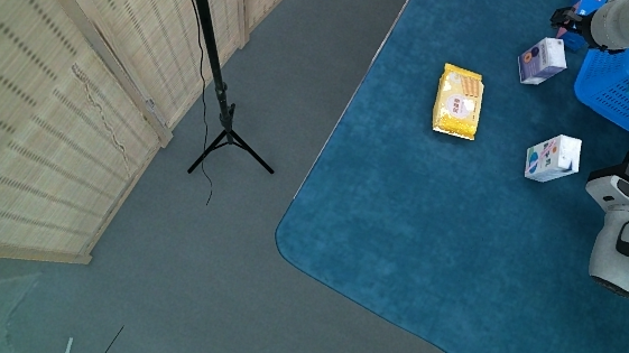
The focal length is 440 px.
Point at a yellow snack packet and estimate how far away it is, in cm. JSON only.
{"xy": [454, 96], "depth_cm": 89.2}
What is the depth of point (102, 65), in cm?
94.1
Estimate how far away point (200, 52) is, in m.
1.367
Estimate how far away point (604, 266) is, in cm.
72.6
